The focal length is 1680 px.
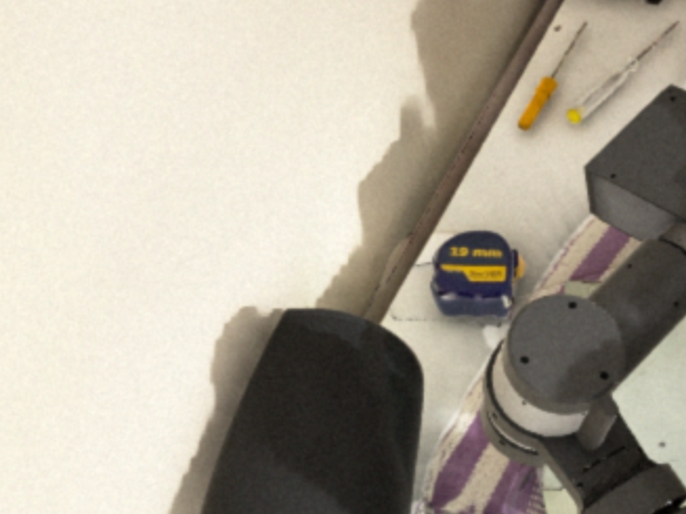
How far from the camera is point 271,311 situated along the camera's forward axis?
115.6cm

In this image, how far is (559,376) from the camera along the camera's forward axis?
0.84 meters

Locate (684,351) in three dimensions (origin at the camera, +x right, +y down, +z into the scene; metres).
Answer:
(0.226, 0.063, 1.135)

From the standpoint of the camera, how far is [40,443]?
94.1cm

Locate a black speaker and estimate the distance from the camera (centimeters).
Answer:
[328,382], 107.5 centimeters

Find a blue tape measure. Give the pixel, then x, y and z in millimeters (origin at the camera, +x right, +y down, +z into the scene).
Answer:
(458,290), at (83, 24, 1230)

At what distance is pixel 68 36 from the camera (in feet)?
2.88

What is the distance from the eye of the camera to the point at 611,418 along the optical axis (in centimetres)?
83.4

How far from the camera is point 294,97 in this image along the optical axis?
1.12 meters

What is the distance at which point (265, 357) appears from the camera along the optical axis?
1.11 meters

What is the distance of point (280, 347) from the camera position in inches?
43.52
